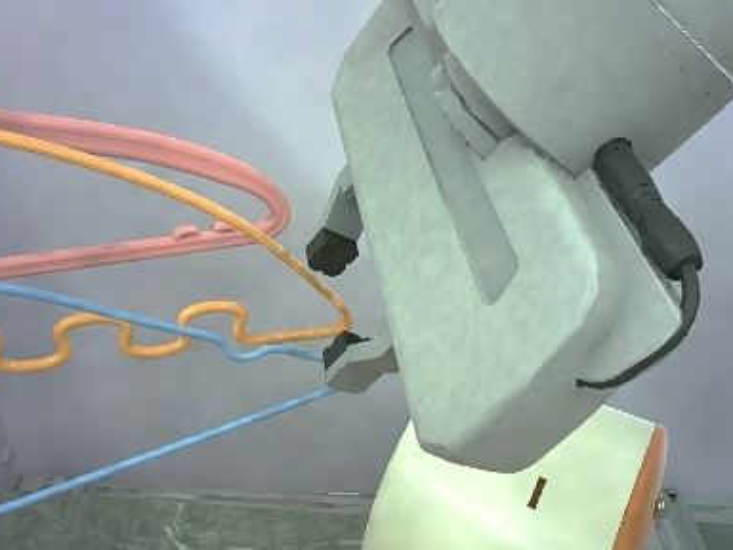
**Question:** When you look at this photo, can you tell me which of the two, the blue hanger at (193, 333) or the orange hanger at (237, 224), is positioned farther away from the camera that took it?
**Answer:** the orange hanger

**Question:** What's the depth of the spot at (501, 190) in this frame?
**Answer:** 0.196 meters

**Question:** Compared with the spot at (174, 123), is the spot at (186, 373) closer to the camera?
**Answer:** no

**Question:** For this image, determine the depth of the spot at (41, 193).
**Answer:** 0.674 meters

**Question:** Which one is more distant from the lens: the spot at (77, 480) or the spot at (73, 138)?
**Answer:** the spot at (73, 138)

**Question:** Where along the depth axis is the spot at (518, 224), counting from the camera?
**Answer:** 0.185 meters

